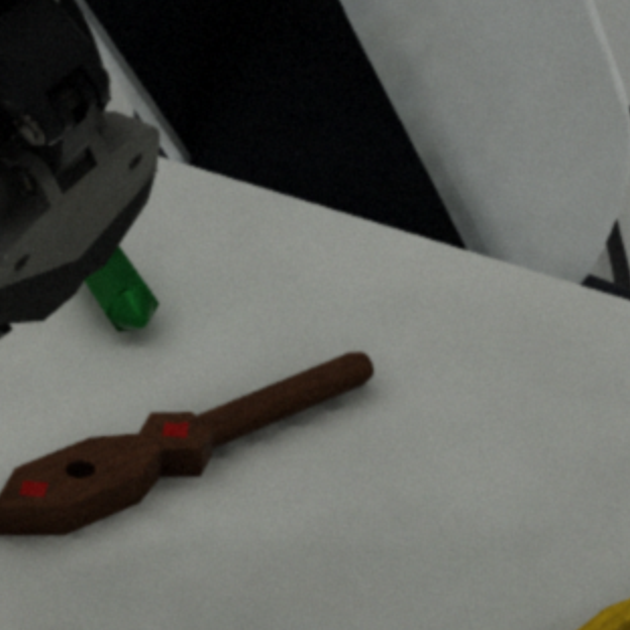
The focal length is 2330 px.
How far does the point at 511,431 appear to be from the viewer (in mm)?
700

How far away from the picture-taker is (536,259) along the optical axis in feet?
4.004

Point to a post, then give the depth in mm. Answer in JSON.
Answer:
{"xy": [93, 473], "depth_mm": 649}

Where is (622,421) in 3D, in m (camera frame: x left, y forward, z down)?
(-0.093, 0.708, 0.032)

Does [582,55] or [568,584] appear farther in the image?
[582,55]

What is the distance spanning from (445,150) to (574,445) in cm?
42.7

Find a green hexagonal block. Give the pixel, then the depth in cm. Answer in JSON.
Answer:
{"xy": [106, 283], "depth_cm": 73.7}

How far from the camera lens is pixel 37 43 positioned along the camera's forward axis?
0.511m

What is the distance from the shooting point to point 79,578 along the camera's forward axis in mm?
623

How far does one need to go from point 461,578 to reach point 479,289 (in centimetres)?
16.4

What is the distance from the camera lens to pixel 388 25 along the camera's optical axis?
1011mm

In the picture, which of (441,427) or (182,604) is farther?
(441,427)

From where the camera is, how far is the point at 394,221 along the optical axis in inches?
48.68

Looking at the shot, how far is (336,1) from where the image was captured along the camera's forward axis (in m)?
1.286

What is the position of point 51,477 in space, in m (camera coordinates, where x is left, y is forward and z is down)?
(0.073, 0.646, 0.045)

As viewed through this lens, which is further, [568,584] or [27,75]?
[568,584]

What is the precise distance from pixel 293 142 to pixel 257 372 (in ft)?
1.796

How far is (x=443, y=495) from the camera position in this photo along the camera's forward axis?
0.667 metres

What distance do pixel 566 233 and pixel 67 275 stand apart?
69.7 centimetres
